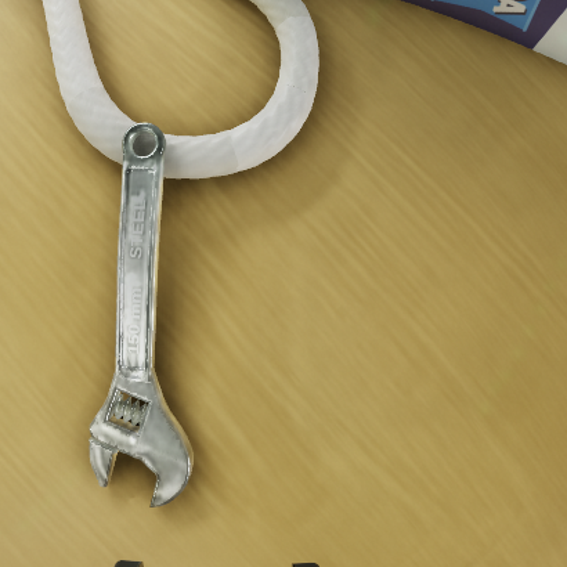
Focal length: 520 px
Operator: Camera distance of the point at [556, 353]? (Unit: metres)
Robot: 0.215 metres
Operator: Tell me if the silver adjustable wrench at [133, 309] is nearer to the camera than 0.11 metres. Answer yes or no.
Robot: no
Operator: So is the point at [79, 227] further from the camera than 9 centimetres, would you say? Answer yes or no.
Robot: yes
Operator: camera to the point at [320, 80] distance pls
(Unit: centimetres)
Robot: 22.0 centimetres
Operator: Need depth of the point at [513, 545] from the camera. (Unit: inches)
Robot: 8.0 inches
